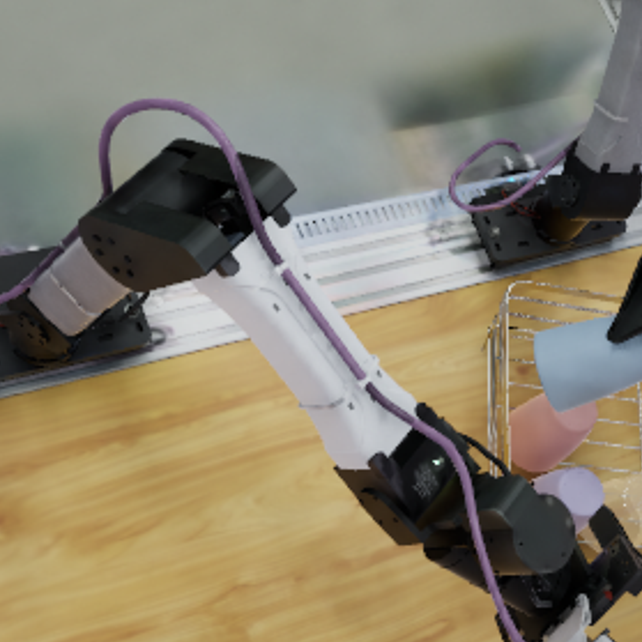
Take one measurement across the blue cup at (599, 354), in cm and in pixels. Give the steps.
Physical size: about 7.0 cm
Edges: (591, 320), (610, 395)
Size in the image = sqrt((610 - 591)^2 + (395 - 320)^2) = 77 px
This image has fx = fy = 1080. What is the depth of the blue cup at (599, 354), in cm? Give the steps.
Depth = focal length * physical size / size in the image = 1080 * 7.0 / 77 = 98.2 cm
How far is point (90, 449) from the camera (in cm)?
106.3
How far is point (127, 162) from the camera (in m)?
1.17
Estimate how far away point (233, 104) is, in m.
1.24
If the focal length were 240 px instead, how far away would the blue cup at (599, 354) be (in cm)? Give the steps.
Depth = focal length * physical size / size in the image = 240 * 7.0 / 77 = 21.8 cm
